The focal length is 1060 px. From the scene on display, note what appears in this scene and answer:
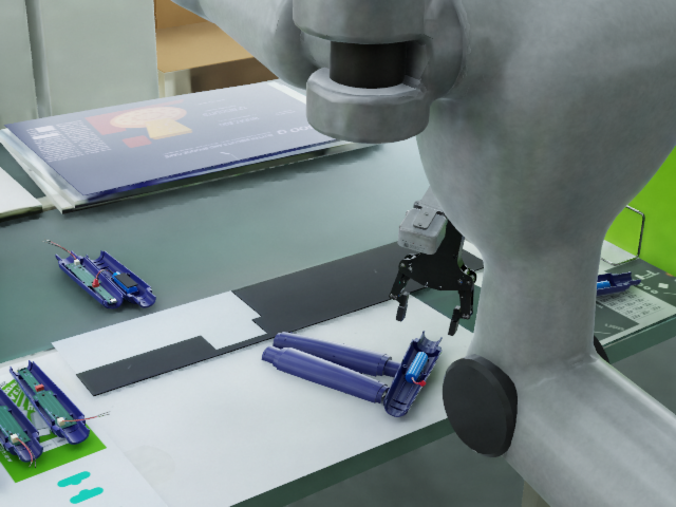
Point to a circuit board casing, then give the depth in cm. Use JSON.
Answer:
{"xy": [111, 297], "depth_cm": 140.9}

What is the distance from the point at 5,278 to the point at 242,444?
0.524 metres

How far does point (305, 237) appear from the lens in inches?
63.47

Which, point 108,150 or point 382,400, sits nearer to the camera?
point 382,400

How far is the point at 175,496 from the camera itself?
1060 millimetres

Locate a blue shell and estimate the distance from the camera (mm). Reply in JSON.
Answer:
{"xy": [40, 394], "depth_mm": 1192}

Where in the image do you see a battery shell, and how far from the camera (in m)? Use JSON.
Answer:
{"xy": [413, 362], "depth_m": 1.259}

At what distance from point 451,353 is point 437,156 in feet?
1.451

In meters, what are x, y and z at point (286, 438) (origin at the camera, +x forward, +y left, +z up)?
(1.149, 0.056, -0.201)

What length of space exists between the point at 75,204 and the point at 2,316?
31.2cm

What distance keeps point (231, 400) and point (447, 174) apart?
1.413ft

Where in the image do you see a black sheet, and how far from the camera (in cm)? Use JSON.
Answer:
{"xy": [341, 278], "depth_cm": 147.7}

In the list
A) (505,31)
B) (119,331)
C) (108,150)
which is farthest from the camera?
(108,150)

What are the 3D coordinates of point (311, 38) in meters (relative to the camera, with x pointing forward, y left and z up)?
(0.833, 0.021, 0.169)

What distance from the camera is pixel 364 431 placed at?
116.4cm

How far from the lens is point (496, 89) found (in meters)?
0.835

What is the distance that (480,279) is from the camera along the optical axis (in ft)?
4.875

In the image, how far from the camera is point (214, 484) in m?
1.079

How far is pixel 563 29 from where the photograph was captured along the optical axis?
82.1 cm

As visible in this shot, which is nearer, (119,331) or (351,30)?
(351,30)

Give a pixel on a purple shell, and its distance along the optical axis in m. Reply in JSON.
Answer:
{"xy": [306, 367], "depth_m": 1.251}

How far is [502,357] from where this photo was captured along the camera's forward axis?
1.032 m
